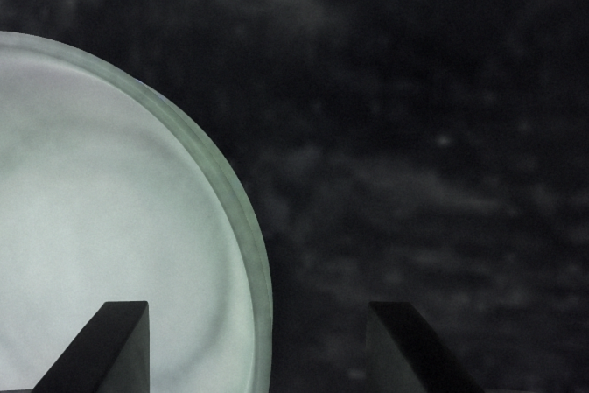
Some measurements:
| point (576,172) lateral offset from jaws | 7 cm to the right. |
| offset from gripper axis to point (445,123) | 5 cm to the right / 3 cm up. |
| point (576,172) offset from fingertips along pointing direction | 5 cm. |
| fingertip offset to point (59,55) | 4 cm to the left / 5 cm up / 2 cm forward. |
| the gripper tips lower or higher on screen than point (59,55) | Lower. |
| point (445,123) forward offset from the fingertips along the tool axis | 6 cm. |
